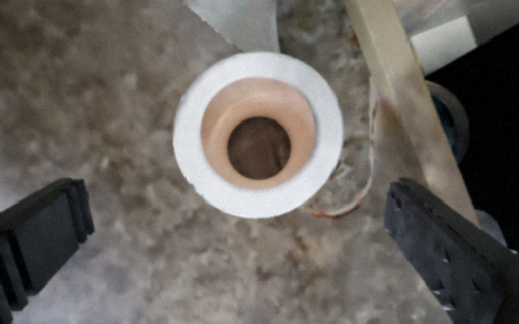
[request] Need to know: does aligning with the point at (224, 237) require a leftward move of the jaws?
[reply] Yes.
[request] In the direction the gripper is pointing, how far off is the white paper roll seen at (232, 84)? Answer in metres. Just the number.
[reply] 0.057
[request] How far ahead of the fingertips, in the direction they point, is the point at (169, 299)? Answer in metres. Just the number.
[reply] 0.097
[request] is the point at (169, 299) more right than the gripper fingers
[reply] No.
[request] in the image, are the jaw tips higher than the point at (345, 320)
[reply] Yes.
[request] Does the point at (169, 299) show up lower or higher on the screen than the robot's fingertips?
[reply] Lower.
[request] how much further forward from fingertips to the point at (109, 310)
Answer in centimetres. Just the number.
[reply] 9.4
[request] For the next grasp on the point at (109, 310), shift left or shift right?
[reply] left
